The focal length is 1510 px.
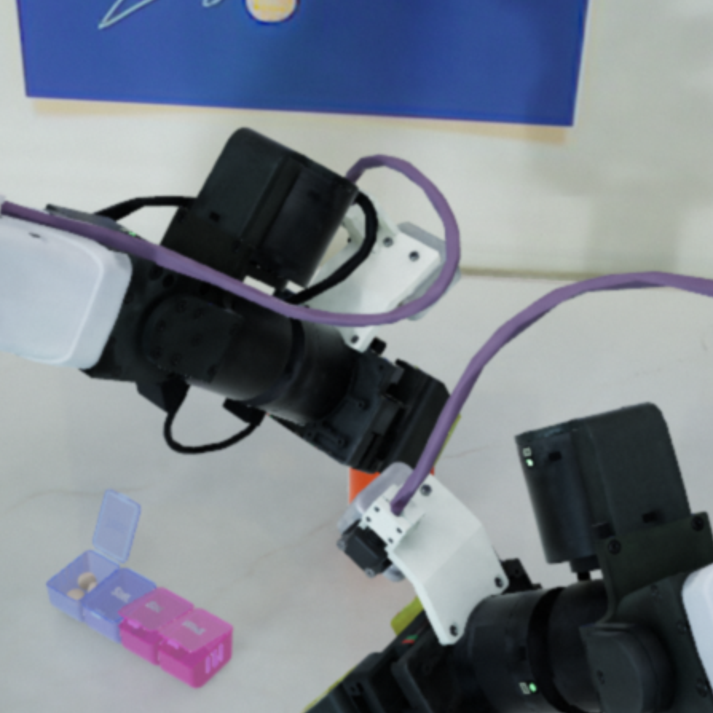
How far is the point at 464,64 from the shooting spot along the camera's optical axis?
1130 millimetres

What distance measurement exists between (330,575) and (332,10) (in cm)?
42.9

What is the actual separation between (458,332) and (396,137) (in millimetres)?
158

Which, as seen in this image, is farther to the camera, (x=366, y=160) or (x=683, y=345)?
(x=683, y=345)

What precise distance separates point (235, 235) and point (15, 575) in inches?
12.74

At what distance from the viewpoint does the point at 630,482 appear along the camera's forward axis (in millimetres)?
611

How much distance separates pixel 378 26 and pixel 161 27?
6.37 inches

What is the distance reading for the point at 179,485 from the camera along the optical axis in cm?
99.8

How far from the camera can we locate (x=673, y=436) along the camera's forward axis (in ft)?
3.455

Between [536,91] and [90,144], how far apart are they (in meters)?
0.350

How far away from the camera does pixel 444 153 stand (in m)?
1.174

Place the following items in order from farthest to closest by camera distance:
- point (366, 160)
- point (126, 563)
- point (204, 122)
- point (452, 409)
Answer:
point (204, 122), point (126, 563), point (366, 160), point (452, 409)

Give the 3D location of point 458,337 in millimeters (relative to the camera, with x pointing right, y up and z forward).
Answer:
(77, 14, 1147)

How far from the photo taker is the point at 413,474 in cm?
65.5

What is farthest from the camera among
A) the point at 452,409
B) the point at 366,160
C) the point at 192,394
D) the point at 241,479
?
the point at 192,394

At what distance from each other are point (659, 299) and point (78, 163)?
472 mm

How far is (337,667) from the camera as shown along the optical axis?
0.869 metres

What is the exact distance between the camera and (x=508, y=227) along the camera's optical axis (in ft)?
3.961

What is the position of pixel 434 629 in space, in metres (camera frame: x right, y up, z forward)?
(0.035, -0.123, 0.681)

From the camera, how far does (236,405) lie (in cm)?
79.4

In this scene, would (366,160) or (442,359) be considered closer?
(366,160)

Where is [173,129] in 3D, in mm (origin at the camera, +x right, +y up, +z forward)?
(-143, 176, 1180)

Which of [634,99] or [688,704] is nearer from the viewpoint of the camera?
[688,704]
